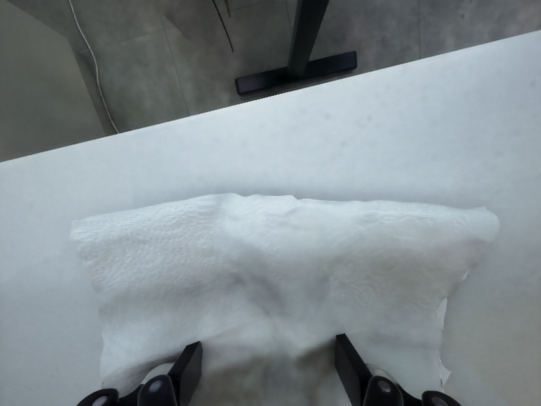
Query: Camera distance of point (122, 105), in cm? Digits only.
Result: 88.5
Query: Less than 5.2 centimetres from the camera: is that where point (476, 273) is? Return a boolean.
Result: false
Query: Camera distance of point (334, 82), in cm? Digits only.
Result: 9.3
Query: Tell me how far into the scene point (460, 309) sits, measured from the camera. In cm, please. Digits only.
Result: 12.1
